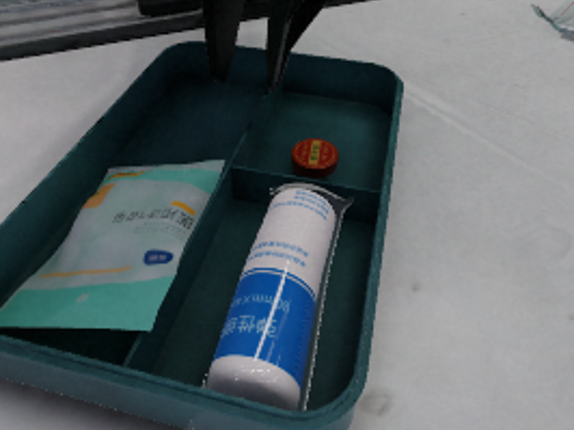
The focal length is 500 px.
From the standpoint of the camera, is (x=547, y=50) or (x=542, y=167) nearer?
(x=542, y=167)

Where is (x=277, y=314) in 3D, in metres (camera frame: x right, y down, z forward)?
(-0.003, 0.032, 0.182)

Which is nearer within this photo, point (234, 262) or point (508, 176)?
point (234, 262)

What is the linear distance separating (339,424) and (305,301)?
0.130 ft

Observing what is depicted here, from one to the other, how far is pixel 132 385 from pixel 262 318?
0.146ft

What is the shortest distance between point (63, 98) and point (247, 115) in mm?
127

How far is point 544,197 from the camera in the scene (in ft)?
0.87

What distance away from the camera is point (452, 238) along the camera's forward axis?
247mm

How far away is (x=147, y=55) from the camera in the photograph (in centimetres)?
36.7

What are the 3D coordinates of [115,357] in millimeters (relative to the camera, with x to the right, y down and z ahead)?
(-65, 51, 206)

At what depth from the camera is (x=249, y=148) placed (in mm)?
272

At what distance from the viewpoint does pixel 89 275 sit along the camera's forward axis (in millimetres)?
214

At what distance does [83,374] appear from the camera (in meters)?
0.17

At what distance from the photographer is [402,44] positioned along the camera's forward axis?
37.9 centimetres

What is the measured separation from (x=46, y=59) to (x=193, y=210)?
0.22 m

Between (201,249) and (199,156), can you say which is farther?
(199,156)

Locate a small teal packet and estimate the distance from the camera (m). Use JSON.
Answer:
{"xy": [115, 290], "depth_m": 0.201}

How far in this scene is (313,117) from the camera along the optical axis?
308 millimetres
